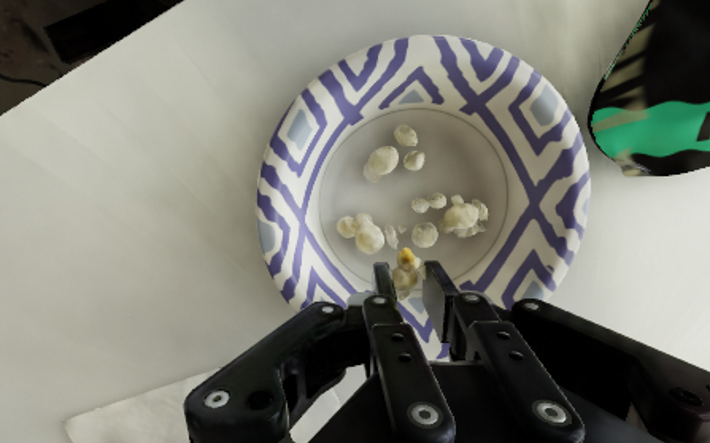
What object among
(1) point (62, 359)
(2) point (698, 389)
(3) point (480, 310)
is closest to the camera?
(2) point (698, 389)

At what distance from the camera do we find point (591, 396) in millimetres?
105

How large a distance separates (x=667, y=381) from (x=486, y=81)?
117 millimetres

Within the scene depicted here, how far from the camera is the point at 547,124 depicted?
0.153m

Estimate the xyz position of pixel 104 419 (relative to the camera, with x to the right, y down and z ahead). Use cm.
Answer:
(-16.7, 13.2, 22.6)

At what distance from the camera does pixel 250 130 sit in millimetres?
185

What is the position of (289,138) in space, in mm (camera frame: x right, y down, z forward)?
(-27, -34, 150)

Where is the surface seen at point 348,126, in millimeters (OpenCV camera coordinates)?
(-3, -45, 176)

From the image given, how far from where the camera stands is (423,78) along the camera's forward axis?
155 millimetres

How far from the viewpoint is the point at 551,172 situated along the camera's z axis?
0.164 m

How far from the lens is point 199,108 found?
0.181 metres

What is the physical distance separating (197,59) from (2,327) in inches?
7.96

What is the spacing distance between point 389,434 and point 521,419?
0.026 meters

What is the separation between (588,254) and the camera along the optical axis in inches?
8.12

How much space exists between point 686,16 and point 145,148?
24.0cm

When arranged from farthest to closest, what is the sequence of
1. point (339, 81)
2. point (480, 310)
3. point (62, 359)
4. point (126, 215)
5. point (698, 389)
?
1. point (62, 359)
2. point (126, 215)
3. point (339, 81)
4. point (480, 310)
5. point (698, 389)

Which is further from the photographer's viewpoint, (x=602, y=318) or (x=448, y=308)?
(x=602, y=318)

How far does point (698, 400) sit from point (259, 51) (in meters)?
0.196

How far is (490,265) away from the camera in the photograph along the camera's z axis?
195mm

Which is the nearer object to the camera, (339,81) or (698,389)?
(698,389)

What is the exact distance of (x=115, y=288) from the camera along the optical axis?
0.205 metres

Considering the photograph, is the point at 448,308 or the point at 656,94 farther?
the point at 656,94

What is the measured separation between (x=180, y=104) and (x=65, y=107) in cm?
5.7
